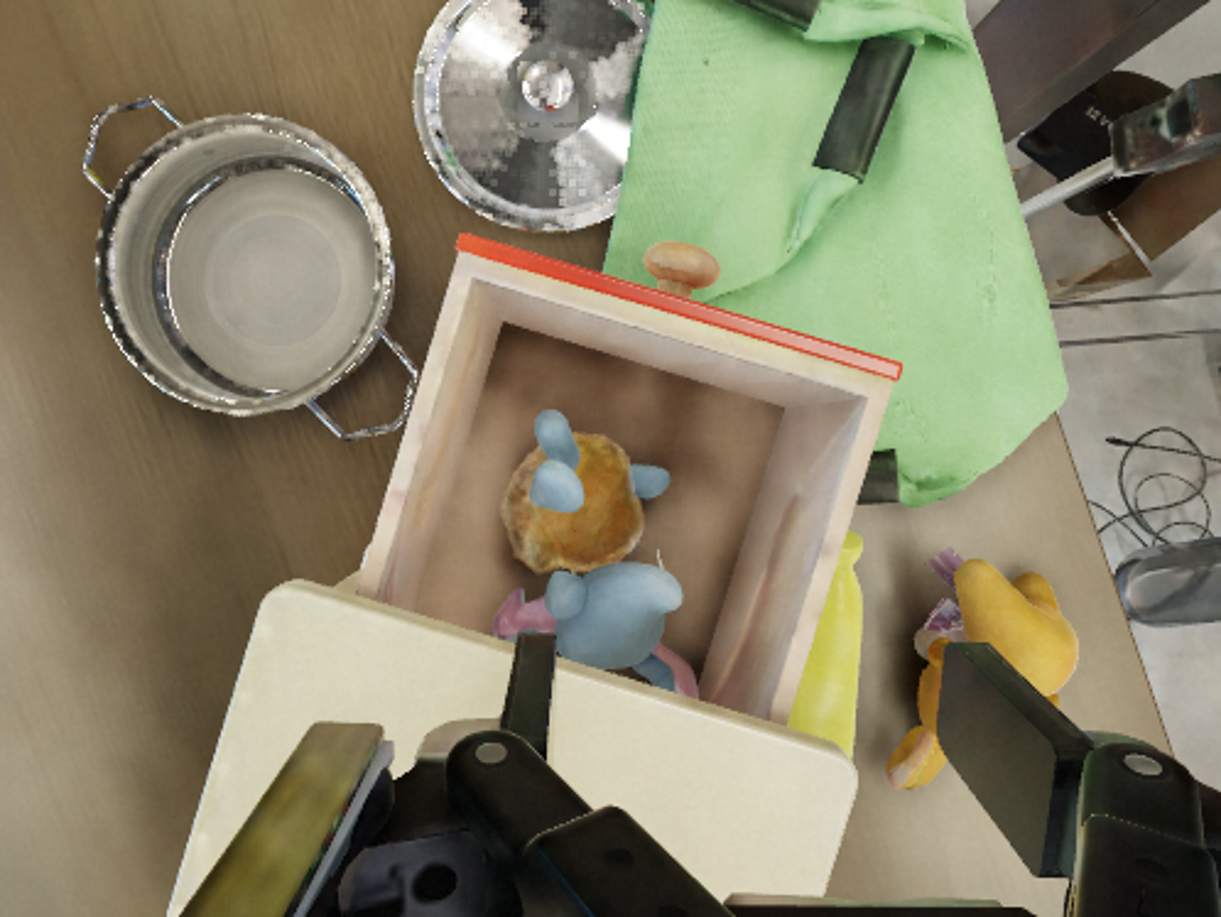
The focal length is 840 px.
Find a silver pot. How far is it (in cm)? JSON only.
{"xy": [283, 221], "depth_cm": 30.7}
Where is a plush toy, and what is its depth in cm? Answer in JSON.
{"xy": [601, 513], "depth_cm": 25.9}
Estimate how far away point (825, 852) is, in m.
0.199
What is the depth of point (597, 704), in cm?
19.9
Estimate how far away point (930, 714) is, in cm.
28.1
